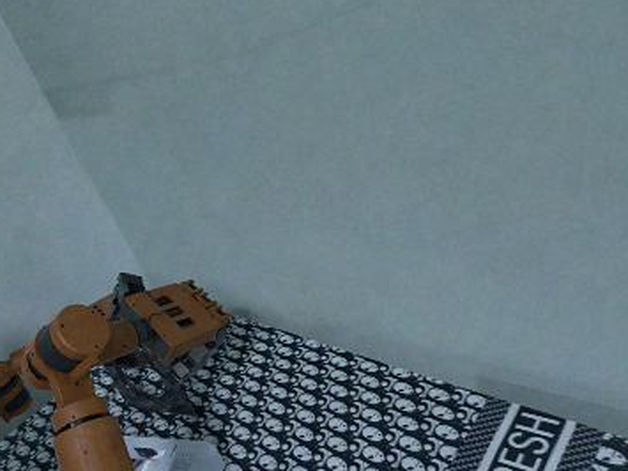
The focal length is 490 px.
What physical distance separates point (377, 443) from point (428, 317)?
275mm

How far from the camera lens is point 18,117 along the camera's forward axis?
4.096ft

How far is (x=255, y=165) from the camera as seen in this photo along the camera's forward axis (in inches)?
40.33

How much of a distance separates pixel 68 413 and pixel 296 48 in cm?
64.0

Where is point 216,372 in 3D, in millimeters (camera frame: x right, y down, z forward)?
(-237, 329, 1128)

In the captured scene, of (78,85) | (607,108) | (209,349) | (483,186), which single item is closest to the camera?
(607,108)

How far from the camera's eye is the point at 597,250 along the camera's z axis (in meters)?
0.755

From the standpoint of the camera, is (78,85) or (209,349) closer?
(209,349)

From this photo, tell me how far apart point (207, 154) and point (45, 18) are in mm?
511

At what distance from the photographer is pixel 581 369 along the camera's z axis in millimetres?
882

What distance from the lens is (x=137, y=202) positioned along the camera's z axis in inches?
53.52

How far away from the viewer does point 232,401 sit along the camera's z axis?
103.5 centimetres

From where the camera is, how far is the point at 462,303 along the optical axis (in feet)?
3.082

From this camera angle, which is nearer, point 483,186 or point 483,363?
point 483,186

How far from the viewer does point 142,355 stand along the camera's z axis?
38.09 inches

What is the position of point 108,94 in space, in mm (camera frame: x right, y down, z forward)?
(-497, -334, 1153)

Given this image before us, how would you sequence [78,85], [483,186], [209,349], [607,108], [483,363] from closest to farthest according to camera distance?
[607,108] < [483,186] < [209,349] < [483,363] < [78,85]

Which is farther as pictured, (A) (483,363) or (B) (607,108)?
(A) (483,363)

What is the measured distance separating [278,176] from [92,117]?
58.4cm

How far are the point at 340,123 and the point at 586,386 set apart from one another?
629 mm

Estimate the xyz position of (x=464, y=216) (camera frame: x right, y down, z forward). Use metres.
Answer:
(0.239, -0.027, 0.836)

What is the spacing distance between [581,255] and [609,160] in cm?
15.5

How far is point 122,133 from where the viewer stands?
1210 millimetres
